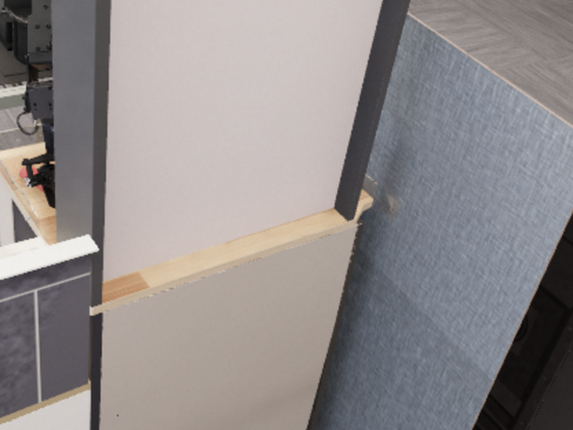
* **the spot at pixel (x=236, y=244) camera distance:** 963 mm.
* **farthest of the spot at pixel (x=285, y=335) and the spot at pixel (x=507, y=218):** The spot at pixel (x=285, y=335).
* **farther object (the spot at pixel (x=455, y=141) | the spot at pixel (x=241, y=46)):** The spot at pixel (x=455, y=141).
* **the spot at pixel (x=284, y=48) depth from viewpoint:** 832 mm.
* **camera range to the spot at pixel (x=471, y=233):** 969 mm.
